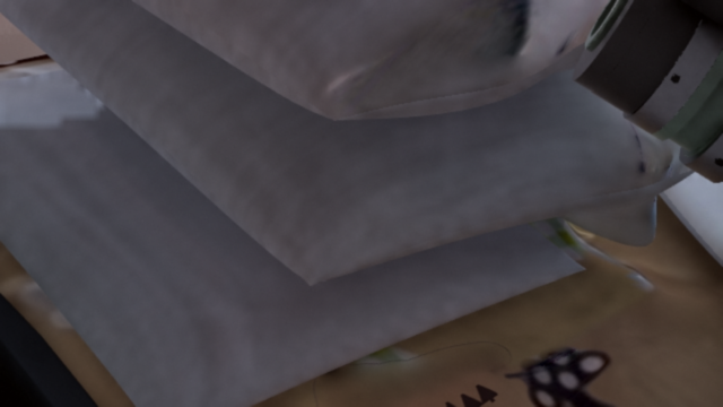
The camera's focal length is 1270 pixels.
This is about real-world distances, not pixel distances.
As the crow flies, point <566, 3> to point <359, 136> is 20.8 cm.
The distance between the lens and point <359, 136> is 100.1 cm.
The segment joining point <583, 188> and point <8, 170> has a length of 51.5 cm.
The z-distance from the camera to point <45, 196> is 112.2 cm.
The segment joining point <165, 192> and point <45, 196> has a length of 10.5 cm.
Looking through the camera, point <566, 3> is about 87.7 cm away.
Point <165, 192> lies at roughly 113.7 cm from the camera.
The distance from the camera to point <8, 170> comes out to 115.3 cm.
